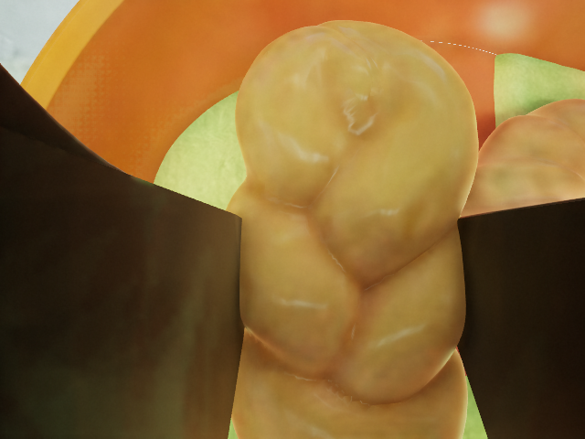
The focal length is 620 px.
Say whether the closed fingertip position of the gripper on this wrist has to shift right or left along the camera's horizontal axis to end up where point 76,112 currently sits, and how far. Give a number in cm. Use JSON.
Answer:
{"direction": "left", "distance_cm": 4.6}

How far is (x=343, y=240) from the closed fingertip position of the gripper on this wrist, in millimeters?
17

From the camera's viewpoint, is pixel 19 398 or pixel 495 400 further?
pixel 495 400

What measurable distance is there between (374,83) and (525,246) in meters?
0.032

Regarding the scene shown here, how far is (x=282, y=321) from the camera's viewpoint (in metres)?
0.085

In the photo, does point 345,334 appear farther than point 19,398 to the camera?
Yes

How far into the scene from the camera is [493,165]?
0.122 m

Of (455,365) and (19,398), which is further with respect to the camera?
(455,365)

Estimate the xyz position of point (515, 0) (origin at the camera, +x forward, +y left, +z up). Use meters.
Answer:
(0.135, -0.049, 0.048)

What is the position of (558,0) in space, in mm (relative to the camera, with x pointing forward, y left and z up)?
(131, -57, 47)

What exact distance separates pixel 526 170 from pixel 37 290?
11.0 cm

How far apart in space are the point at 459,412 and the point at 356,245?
0.032m

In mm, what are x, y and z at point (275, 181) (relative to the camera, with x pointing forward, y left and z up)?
(89, 2, 5)

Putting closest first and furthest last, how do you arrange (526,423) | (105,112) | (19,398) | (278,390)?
(19,398) → (526,423) → (278,390) → (105,112)

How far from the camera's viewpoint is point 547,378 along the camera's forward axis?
0.064 m

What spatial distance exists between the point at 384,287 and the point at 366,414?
1.8 centimetres

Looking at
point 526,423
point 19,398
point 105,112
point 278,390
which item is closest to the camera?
point 19,398

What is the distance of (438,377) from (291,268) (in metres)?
0.029

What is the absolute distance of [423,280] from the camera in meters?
0.087

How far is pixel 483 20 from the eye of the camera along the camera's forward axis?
141mm

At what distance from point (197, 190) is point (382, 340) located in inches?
2.60

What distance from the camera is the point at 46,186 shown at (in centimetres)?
2.5

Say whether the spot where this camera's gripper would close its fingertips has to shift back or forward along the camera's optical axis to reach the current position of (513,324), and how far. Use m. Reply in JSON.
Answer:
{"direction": "back", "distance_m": 0.030}

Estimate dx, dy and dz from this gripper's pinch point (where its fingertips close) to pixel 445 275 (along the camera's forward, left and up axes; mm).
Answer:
(-15, -14, -4)

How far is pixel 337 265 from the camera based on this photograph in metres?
0.086

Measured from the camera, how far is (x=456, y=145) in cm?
8.5

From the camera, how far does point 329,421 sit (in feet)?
0.286
